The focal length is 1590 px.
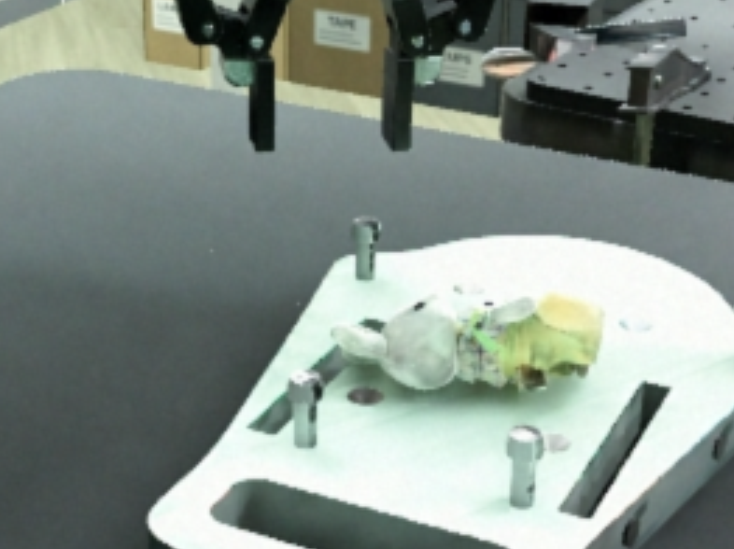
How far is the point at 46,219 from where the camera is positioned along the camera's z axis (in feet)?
2.50

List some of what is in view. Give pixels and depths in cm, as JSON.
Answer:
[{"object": "white bunny toy", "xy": [536, 323], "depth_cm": 55.4}]

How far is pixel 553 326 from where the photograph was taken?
1.813 ft

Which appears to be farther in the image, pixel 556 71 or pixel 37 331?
pixel 556 71

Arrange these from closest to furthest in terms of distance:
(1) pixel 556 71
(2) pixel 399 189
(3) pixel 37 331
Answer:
(3) pixel 37 331 < (2) pixel 399 189 < (1) pixel 556 71

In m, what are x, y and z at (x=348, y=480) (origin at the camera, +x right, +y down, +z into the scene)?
(-0.006, 0.066, 0.518)

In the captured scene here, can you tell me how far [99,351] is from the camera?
641mm

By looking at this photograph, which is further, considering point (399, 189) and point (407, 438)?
point (399, 189)

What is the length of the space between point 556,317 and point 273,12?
0.15m

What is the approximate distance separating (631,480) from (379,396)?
0.10 m

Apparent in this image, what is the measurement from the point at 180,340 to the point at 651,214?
25.7 centimetres

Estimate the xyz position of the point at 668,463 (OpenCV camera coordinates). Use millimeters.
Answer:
(100, 63, 531)

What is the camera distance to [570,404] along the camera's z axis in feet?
1.85

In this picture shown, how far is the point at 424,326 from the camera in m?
0.56

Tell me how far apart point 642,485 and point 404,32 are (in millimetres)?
196

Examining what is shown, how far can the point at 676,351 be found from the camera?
60.3cm

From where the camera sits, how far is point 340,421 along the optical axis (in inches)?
21.73

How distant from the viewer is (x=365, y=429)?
54.7 cm
